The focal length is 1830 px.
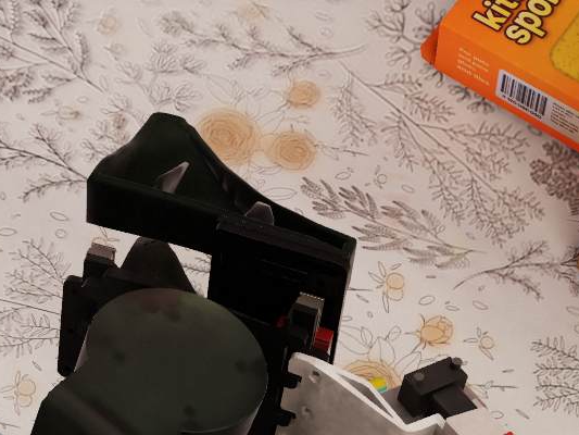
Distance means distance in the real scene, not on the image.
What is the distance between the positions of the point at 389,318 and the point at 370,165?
3.96 inches

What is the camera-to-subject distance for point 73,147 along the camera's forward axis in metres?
1.10

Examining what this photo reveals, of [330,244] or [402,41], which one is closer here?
[330,244]

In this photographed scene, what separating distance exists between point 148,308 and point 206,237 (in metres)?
0.10

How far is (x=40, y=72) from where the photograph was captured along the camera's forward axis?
1127mm

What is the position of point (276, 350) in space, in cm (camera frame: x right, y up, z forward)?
(-0.5, -4.7, 65.1)

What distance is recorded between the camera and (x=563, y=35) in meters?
1.10

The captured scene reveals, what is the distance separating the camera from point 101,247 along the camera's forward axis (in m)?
0.66

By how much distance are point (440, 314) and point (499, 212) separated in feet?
0.25

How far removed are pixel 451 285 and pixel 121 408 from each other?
562 mm

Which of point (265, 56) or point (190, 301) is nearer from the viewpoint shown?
point (190, 301)

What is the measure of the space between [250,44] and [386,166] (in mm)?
119

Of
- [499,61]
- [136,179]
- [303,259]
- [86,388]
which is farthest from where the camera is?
[499,61]

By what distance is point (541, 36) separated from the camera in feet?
3.62

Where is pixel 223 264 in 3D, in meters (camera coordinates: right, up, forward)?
(-0.024, -0.017, 0.659)

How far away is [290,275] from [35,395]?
415 millimetres

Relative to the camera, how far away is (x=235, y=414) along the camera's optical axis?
541mm

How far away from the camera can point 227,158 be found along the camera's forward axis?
1105 millimetres

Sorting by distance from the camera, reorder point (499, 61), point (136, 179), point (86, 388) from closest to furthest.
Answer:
point (86, 388) → point (136, 179) → point (499, 61)

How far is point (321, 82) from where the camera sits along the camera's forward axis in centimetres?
113.2

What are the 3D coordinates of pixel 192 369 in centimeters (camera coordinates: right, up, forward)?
(-2.9, -4.5, 54.9)

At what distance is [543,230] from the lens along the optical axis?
42.96 inches
